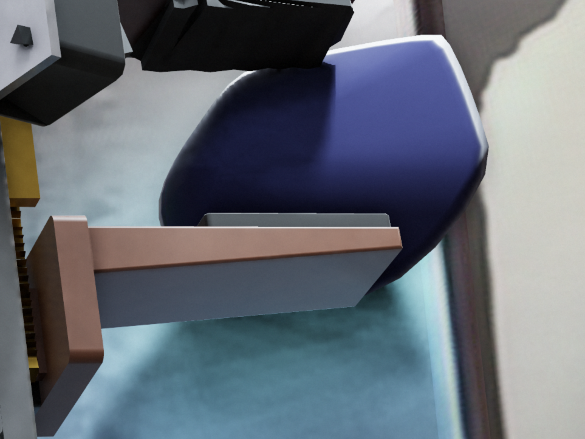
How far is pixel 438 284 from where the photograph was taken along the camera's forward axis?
0.56m

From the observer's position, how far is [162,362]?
1.830 ft

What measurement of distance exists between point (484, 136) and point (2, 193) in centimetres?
10.8

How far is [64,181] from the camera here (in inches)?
22.69

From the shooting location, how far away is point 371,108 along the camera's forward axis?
21.27 inches

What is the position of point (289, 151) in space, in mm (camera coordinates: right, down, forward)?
(-1, -13, 530)

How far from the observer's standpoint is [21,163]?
49.0 cm

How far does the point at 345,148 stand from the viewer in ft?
1.75

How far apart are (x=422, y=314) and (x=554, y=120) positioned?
0.05 meters

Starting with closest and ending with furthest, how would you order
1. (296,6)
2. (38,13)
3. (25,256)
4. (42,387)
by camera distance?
(38,13), (42,387), (296,6), (25,256)

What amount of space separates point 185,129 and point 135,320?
0.07 meters

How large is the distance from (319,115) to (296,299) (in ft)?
0.12

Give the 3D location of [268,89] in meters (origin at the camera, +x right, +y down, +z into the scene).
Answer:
(-0.005, -0.025, 0.543)

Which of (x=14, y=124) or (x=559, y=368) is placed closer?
(x=14, y=124)

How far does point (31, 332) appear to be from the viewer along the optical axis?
492mm

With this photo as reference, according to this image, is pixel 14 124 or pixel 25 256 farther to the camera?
pixel 25 256

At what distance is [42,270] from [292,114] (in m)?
0.07

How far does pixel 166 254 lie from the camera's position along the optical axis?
49.6 cm

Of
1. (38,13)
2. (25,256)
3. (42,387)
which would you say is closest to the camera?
(38,13)

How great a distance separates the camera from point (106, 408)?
21.88 inches

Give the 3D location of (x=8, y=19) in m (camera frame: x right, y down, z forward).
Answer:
(-0.047, -0.033, 0.467)

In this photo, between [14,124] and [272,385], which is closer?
[14,124]

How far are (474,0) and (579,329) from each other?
0.07m
